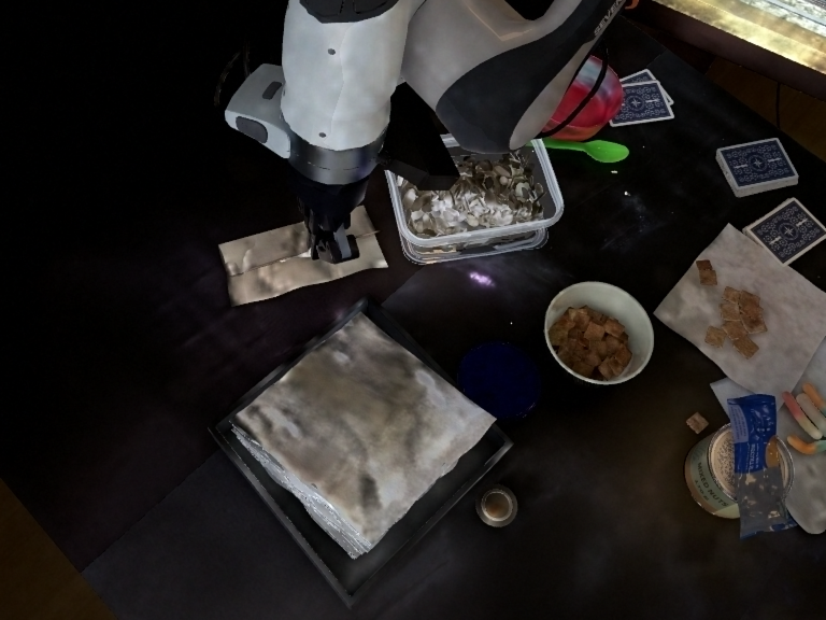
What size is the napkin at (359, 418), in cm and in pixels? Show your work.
Physical size ≈ 16.9 cm
Edge pixels: (296, 363), (434, 482)
Size in pixels = √((434 - 296)² + (482 - 363)²) = 182 px
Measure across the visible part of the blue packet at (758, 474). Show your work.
Physical size ≈ 13.1 cm
Edge pixels: (745, 396), (768, 531)
Size in pixels = √((768 - 745)² + (531 - 396)²) = 137 px
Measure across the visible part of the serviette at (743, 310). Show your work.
Physical size ≈ 16.5 cm
Edge pixels: (688, 269), (810, 360)
Size in pixels = √((810 - 688)² + (360 - 269)²) = 152 px
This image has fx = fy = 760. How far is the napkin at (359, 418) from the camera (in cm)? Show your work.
Depth = focal length · physical size / size in pixels = 760 · 16.9 / 182 = 70.6 cm
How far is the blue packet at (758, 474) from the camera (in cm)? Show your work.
Depth = focal length · physical size / size in pixels = 760 · 13.1 / 137 = 72.7 cm
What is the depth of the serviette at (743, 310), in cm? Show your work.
Depth = focal length · physical size / size in pixels = 760 · 16.5 / 152 = 82.5 cm
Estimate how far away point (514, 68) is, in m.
0.531
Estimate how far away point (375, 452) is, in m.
0.694
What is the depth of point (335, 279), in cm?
85.1
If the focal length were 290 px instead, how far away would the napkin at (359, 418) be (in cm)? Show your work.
Depth = focal length · physical size / size in pixels = 290 · 16.9 / 182 = 26.9 cm
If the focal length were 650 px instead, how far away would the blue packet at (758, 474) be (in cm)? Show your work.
Depth = focal length · physical size / size in pixels = 650 · 13.1 / 137 = 62.2 cm
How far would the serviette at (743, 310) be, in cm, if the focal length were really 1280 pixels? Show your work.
Depth = focal length · physical size / size in pixels = 1280 · 16.5 / 152 = 138.9 cm
